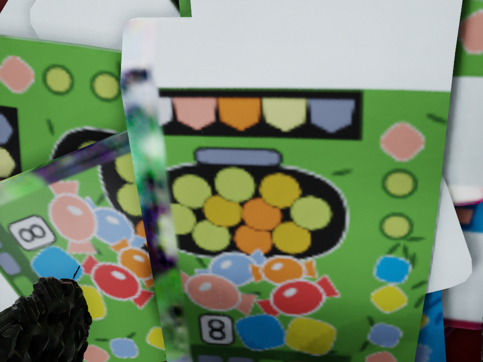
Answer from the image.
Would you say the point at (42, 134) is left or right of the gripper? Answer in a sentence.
To line up with the point at (42, 134), the gripper must shift left.
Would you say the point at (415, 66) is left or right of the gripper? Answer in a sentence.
To line up with the point at (415, 66), the gripper must shift right.
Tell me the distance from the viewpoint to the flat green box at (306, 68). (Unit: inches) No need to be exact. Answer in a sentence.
The flat green box at (306, 68) sits 3 inches from the camera.
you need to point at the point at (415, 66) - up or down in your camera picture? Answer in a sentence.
For the fingers to point right at the point at (415, 66), the wrist-cam view says move up.
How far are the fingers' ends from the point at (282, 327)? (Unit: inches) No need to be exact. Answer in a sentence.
The gap between the jaw tips and the point at (282, 327) is about 1 inch.
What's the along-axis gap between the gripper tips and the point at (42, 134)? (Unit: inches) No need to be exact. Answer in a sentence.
In the gripper's forward direction, the gap from the tips to the point at (42, 134) measures 1 inch.
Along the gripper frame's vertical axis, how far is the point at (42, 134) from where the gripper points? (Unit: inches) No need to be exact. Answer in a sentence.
The up/down offset of the point at (42, 134) from the tool axis, in the tool frame, is 1 inch up.
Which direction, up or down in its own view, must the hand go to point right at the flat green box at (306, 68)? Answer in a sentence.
To face the flat green box at (306, 68) head-on, the arm should shift in its camera frame up.
